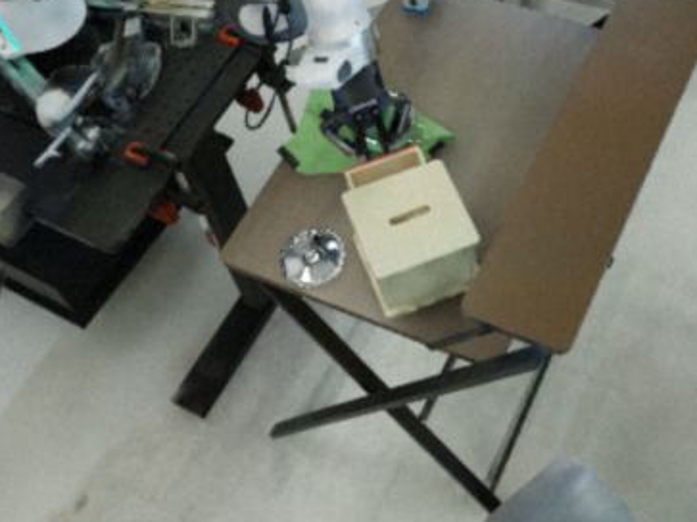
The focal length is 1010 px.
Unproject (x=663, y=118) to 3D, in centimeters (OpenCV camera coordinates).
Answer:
(43.4, -19.7, 135.2)

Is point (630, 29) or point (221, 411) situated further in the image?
point (221, 411)

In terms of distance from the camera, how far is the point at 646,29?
1437mm

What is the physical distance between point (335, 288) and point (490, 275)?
26.4 cm

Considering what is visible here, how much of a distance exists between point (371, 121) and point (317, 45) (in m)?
0.147

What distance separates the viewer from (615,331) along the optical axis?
2101 mm

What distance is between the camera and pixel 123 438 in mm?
2168

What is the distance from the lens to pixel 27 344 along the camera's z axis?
2331mm

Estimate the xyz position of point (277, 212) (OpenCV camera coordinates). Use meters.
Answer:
(-0.105, -0.074, 1.523)

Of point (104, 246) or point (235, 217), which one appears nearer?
point (104, 246)

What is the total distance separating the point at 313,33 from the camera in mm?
1318

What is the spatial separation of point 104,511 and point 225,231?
0.627 m

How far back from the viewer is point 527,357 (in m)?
1.207

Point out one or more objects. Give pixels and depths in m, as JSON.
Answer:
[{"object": "wooden box", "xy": [415, 233], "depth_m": 1.335}]

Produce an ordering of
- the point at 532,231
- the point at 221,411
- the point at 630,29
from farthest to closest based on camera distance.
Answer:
the point at 221,411, the point at 630,29, the point at 532,231

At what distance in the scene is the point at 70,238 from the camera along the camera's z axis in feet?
6.923

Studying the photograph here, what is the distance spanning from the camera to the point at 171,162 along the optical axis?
1.539 metres

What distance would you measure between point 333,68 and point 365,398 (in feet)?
1.993
